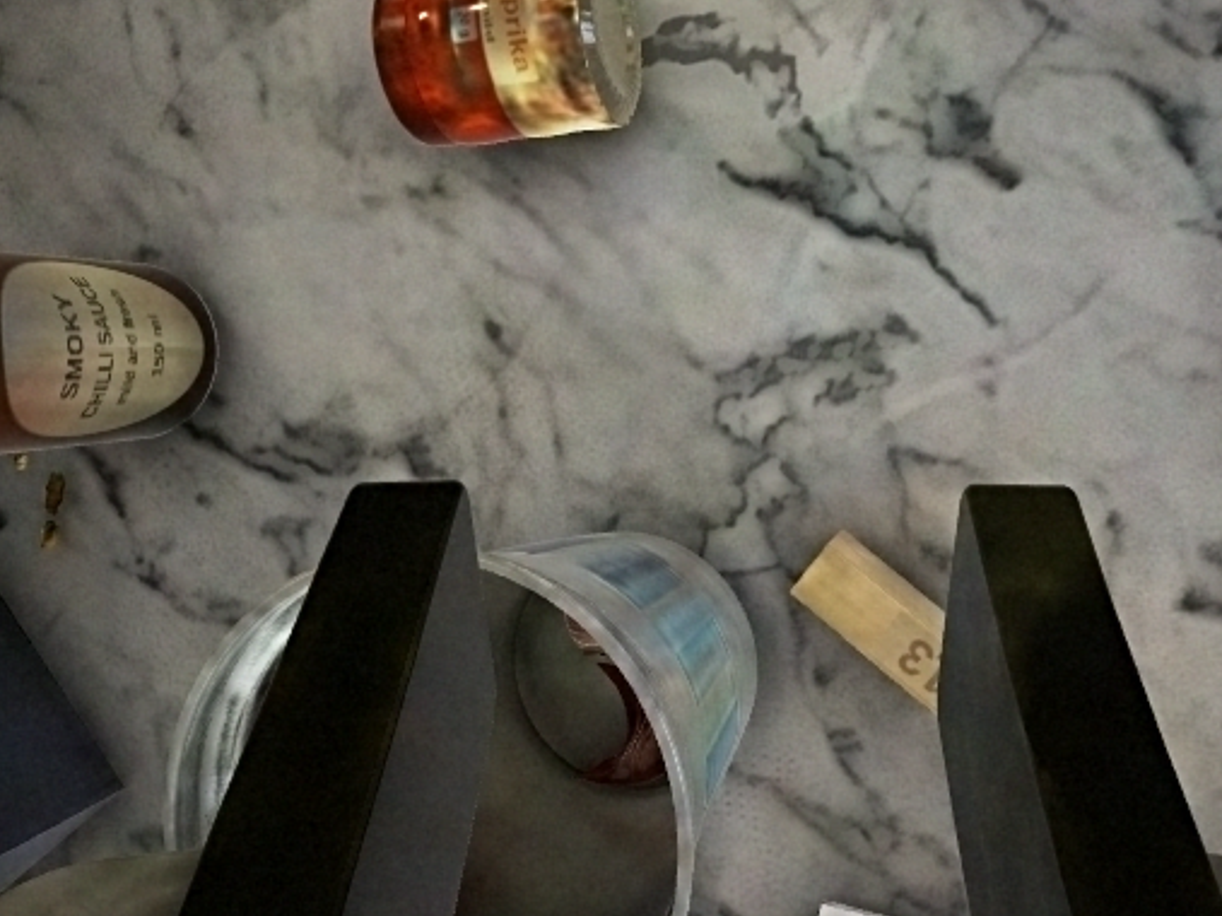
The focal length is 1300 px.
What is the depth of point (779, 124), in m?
0.324
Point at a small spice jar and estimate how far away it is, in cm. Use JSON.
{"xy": [509, 32], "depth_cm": 29.1}
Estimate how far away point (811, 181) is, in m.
0.322
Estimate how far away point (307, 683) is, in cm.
6.7
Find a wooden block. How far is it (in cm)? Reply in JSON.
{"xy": [905, 618], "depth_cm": 29.3}
